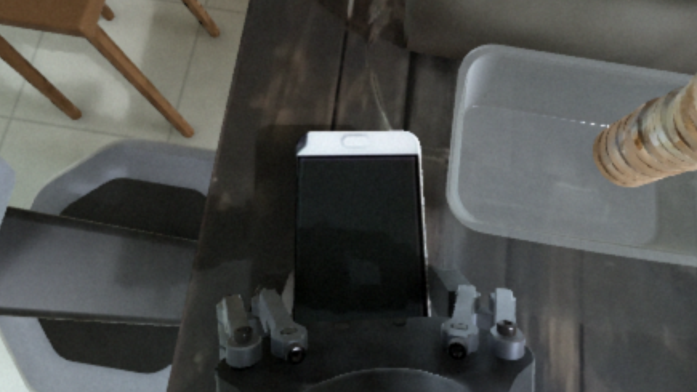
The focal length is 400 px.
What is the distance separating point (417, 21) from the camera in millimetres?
257

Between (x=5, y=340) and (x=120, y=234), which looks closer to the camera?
(x=120, y=234)

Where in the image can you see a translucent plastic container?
(540, 168)

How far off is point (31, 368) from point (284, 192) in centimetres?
67.4

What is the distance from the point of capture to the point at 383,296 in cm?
21.0

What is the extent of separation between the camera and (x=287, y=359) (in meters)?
0.11

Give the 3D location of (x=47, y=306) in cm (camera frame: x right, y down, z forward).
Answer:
(-37.7, 13.8, 50.8)

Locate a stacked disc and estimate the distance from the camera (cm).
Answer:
[696,152], 21.6 cm

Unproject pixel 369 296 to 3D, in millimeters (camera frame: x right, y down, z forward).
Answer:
(11, 52, 210)

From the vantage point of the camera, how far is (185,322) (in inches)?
10.21

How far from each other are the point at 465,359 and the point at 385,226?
10.7 cm

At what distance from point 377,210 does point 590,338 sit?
173mm

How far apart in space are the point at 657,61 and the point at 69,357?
2.773ft

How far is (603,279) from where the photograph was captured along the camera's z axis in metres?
0.27

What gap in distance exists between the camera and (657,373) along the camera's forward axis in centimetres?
26.1

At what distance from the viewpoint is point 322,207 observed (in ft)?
0.72

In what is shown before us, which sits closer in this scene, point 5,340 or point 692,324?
point 692,324

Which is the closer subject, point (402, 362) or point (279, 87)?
point (402, 362)

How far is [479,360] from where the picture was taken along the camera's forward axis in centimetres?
11.5
